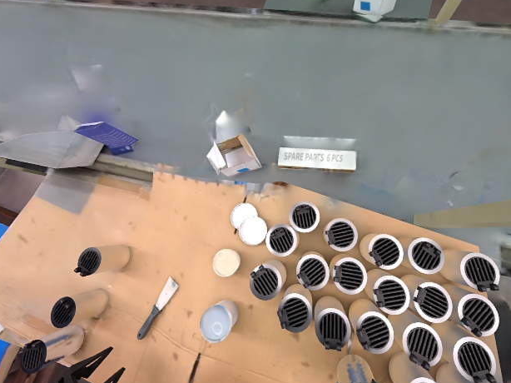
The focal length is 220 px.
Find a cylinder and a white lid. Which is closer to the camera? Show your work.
Cylinder: pixel (344, 231), depth ~ 57.1 cm
White lid: pixel (255, 226), depth ~ 69.2 cm
Comparison: 57.1 < 69.2
Answer: cylinder
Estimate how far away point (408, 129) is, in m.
0.815
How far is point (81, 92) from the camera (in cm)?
104.1
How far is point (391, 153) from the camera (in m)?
0.797
